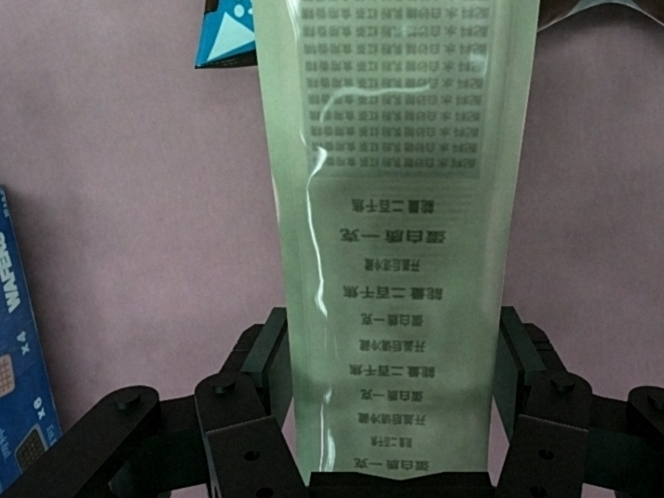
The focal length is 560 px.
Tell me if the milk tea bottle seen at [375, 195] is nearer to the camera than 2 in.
No.
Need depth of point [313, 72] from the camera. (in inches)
About 4.0 in.
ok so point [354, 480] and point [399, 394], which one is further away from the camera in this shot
Point [399, 394].
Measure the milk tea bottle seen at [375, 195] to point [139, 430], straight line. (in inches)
About 2.5 in.
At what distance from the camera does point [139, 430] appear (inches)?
About 4.4 in.
